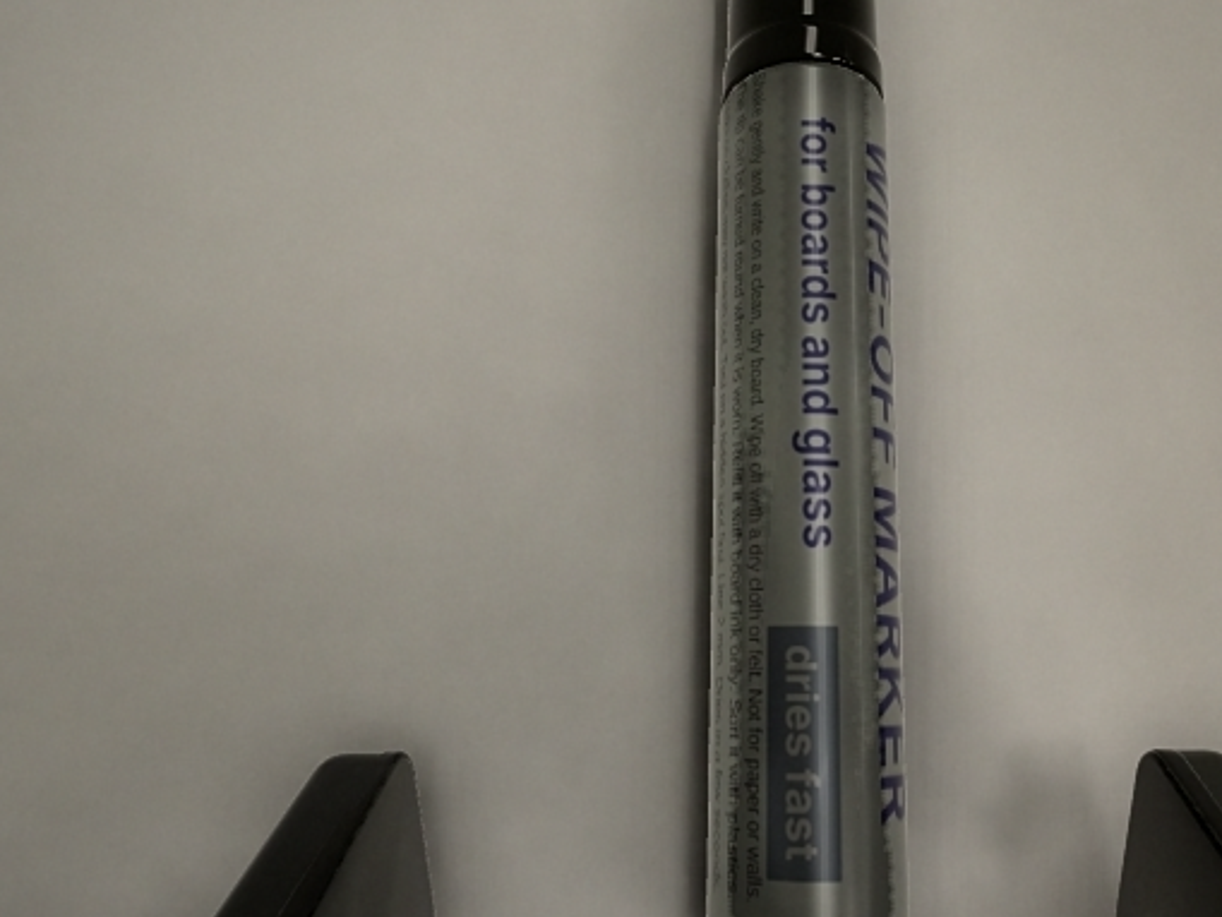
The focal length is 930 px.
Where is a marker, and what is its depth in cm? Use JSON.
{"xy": [807, 764], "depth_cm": 8.0}
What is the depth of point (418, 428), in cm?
10.6
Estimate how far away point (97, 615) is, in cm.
10.2
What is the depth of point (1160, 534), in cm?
10.3
